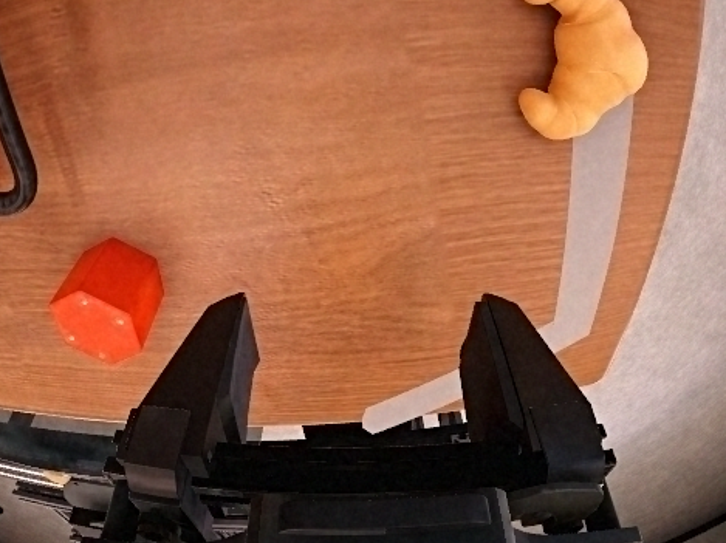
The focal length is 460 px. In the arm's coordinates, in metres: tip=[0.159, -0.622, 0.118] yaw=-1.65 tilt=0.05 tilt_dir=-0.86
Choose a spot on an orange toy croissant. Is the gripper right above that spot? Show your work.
Orange toy croissant: at (596, 27)
Going straight down, the gripper lands at: (346, 185)
Error right in the image ≈ 0.086 m
Error up in the image ≈ 0.070 m
Image right, in the arm's axes = (cos(yaw), sin(yaw)) = (cos(-1.65), sin(-1.65)) = (-0.079, -0.997)
Image up, in the arm's axes = (-sin(yaw), cos(yaw)) = (0.997, -0.079)
Move = error right · image right + error up · image up = 0.086 · (-0.079, -0.997) + 0.070 · (0.997, -0.079) = (0.063, -0.091) m
New position = tip + move = (0.159, -0.622) + (0.063, -0.091) = (0.222, -0.713) m
Length of the move = √(0.063² + (-0.091)²) = 0.111 m
Lined up (within 0.02 m)? 0.111 ≥ 0.02, so no
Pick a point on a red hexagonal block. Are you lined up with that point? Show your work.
Red hexagonal block: at (119, 307)
Going straight down, the gripper lands at: (346, 185)
Error right in the image ≈ -0.090 m
Error up in the image ≈ -0.031 m
Image right, in the arm's axes = (cos(yaw), sin(yaw)) = (cos(-1.65), sin(-1.65)) = (-0.079, -0.997)
Image up, in the arm's axes = (-sin(yaw), cos(yaw)) = (0.997, -0.079)
Move = error right · image right + error up · image up = -0.090 · (-0.079, -0.997) + (-0.031) · (0.997, -0.079) = (-0.024, 0.092) m
New position = tip + move = (0.159, -0.622) + (-0.024, 0.092) = (0.135, -0.530) m
Length of the move = √((-0.024)² + 0.092²) = 0.095 m
Lined up (within 0.02 m)? 0.095 ≥ 0.02, so no
